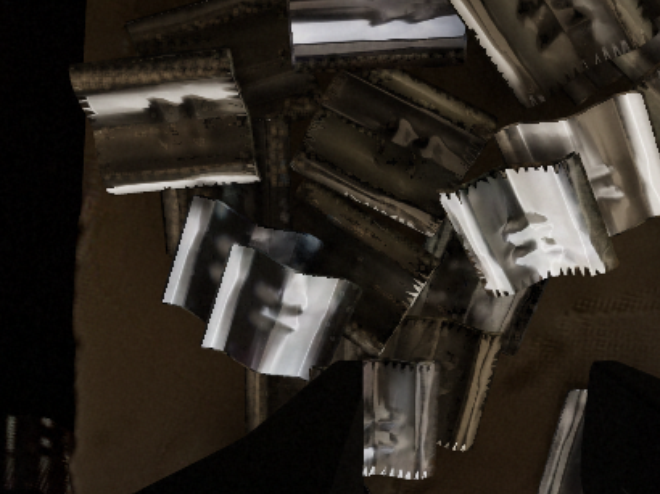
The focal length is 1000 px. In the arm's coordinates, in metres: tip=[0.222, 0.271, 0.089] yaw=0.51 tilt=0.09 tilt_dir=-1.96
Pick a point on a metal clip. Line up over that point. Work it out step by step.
Metal clip: pixel (395, 176)
Going straight down, the gripper lands at: (471, 348)
Gap right in the image ≈ -0.008 m
Gap up in the image ≈ 0.022 m
Image right, in the arm's axes = (cos(yaw), sin(yaw)) = (cos(0.51), sin(0.51)) = (0.873, 0.488)
Image up, in the arm's axes = (-sin(yaw), cos(yaw)) = (-0.488, 0.873)
Move = gap right × image right + gap up × image up = -0.008 × (0.873, 0.488) + 0.022 × (-0.488, 0.873) = (-0.018, 0.015) m
New position = tip + move = (0.222, 0.271) + (-0.018, 0.015) = (0.204, 0.286) m
Distance to move = √((-0.018)² + 0.015²) = 0.023 m
Lined up before the move (within 0.02 m)? 0.023 ≥ 0.02, so no
